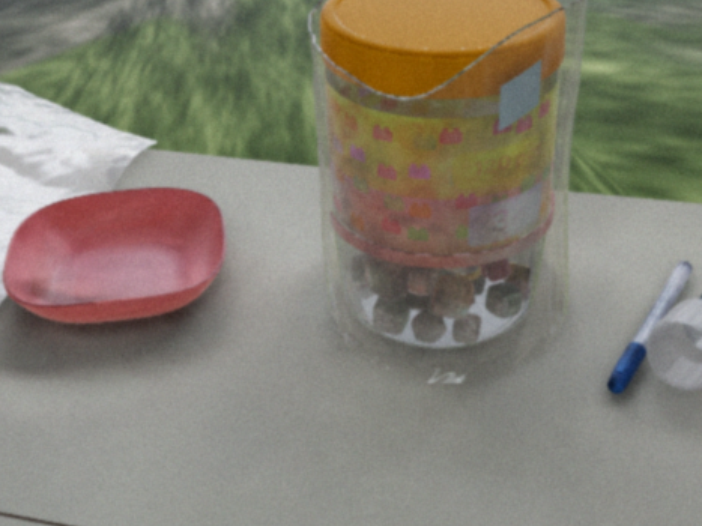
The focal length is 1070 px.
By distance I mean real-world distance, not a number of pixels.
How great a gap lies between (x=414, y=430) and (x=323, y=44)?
0.732ft

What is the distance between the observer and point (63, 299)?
0.720 meters

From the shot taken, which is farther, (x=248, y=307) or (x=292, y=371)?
(x=248, y=307)

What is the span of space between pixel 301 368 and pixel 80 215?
0.225m

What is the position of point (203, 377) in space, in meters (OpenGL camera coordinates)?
(-0.088, -0.069, -0.654)

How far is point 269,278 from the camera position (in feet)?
2.428

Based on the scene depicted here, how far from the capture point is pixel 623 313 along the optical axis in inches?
27.25

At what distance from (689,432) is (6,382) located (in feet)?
1.315

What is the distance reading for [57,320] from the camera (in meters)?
0.685

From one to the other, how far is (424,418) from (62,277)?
28.1cm

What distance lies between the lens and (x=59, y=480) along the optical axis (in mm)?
587

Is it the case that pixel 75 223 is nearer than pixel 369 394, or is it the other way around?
pixel 369 394

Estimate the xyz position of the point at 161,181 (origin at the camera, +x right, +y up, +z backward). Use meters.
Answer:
(-0.150, 0.066, -0.861)

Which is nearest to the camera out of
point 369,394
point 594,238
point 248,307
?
point 369,394

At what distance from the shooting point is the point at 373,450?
0.596 metres

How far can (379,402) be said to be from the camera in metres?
0.629

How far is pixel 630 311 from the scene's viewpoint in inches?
27.29
